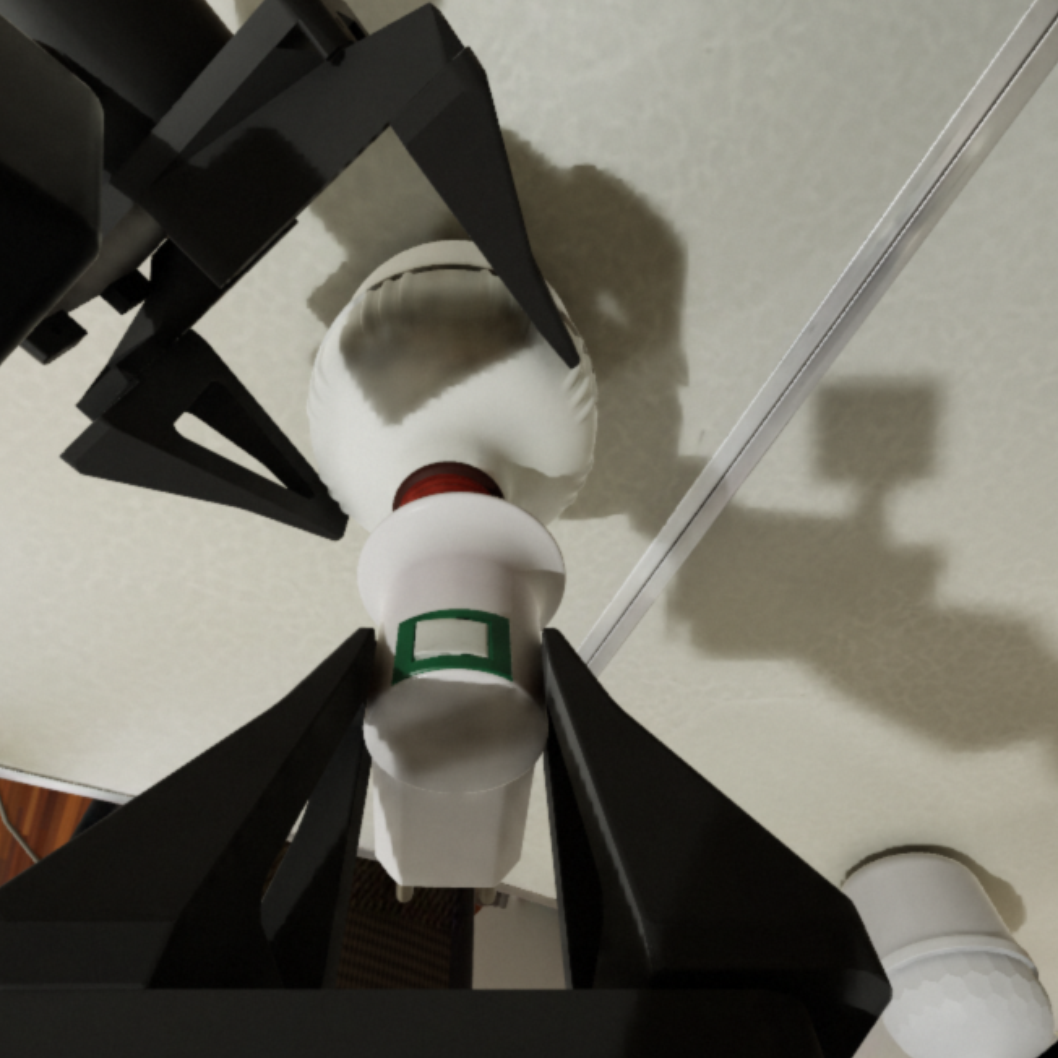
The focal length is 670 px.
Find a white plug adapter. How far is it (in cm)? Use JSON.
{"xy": [434, 800], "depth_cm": 12.5}
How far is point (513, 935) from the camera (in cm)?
162.6
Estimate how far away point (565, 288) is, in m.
0.281
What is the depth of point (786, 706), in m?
0.411
